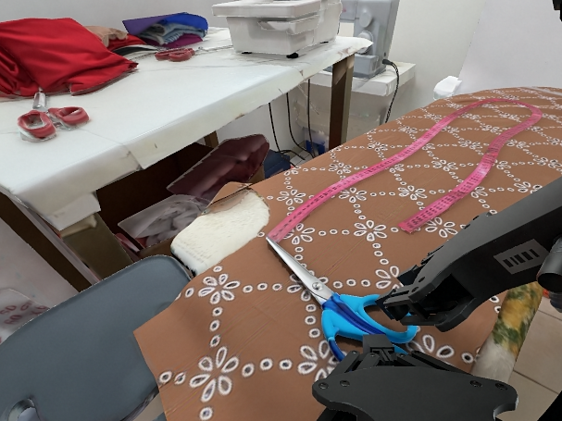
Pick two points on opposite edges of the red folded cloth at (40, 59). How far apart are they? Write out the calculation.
Real size ≈ 14.9 cm
Endpoints: (36, 18), (44, 93)
Apparent size = √((44 - 36)² + (93 - 18)²) = 75 px
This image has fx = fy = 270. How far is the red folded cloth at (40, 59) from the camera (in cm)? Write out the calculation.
Distance from the camera = focal length · real size / apparent size = 270 · 14.9 / 75 = 53.6 cm
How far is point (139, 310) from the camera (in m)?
0.250
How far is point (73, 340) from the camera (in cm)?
23.2
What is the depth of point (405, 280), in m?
0.219
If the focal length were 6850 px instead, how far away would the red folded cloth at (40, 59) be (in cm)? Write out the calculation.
Distance from the camera = focal length · real size / apparent size = 6850 · 14.9 / 75 = 1360.9 cm
